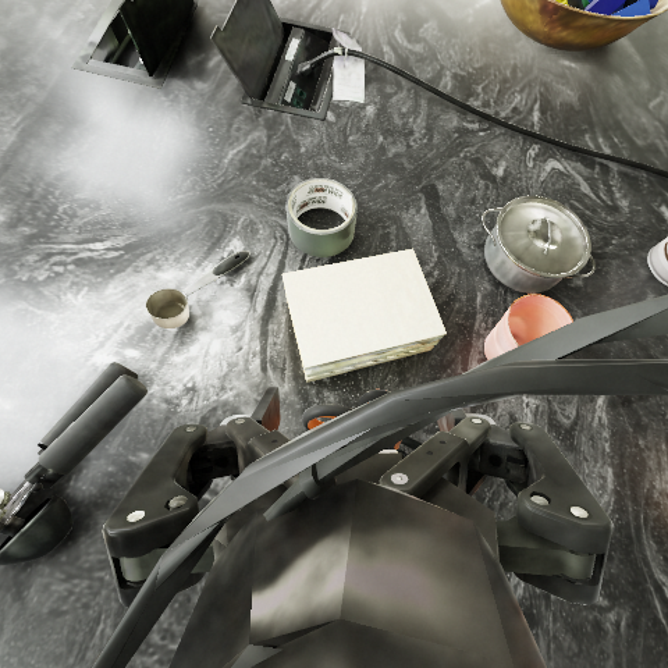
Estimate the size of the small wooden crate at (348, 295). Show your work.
Real size ≈ 15.6 cm
Opposite edges: (293, 328), (431, 295)
Apparent size = sqrt((431 - 293)^2 + (328 - 295)^2) = 142 px
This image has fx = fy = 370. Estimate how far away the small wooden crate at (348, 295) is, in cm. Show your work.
Depth = focal length * real size / apparent size = 370 * 15.6 / 142 = 40.6 cm
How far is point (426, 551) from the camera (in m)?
0.07
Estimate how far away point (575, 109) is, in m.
0.64
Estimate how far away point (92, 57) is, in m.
0.58
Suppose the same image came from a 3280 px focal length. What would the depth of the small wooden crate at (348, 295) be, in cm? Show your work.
Depth = focal length * real size / apparent size = 3280 * 15.6 / 142 = 360.3 cm
